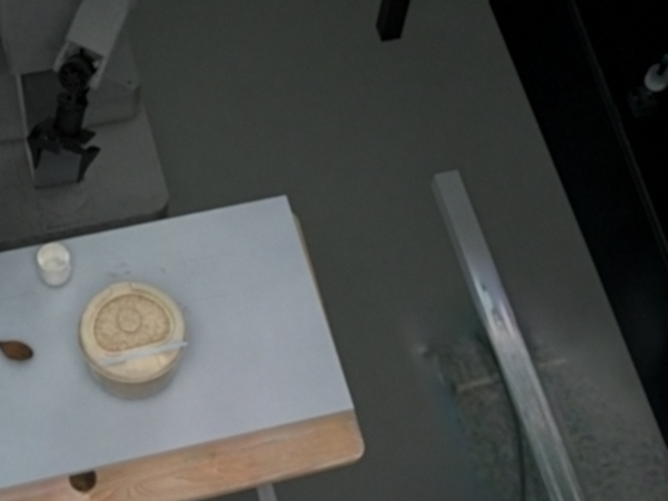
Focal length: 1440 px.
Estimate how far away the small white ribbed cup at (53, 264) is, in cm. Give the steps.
Real size ~ 8.6 cm
Edges: (51, 243), (56, 285)
Size in the image = sqrt((56 - 51)**2 + (285 - 243)**2) = 42 px
Depth = focal length * real size / size in the image = 1440 * 8.6 / 42 = 294.9 cm
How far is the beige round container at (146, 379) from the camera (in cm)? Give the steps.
Real size ~ 22.0 cm
Edges: (109, 286), (159, 389)
Size in the image = sqrt((159 - 109)**2 + (389 - 286)**2) = 114 px
Depth = focal length * real size / size in the image = 1440 * 22.0 / 114 = 277.9 cm
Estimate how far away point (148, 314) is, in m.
2.755
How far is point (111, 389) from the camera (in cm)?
278.7
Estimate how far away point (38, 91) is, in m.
3.129
